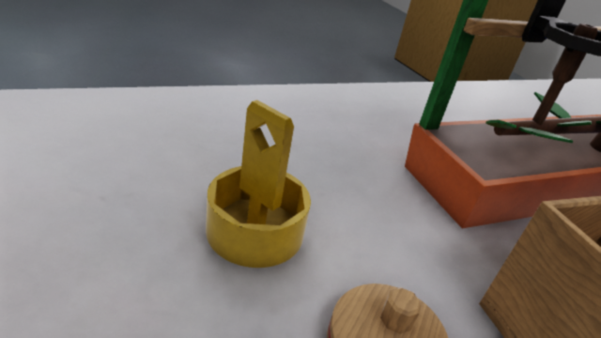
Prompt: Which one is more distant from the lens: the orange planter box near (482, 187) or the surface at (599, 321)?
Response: The orange planter box near (482, 187).

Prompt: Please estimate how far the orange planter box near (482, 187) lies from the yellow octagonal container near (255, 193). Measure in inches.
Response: About 6 in.

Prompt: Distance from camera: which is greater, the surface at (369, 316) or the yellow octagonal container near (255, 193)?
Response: The yellow octagonal container near (255, 193).

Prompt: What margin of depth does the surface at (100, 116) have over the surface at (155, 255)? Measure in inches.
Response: About 5 in.

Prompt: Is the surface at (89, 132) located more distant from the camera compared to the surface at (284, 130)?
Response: Yes.

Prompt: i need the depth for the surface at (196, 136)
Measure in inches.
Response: About 15 in.

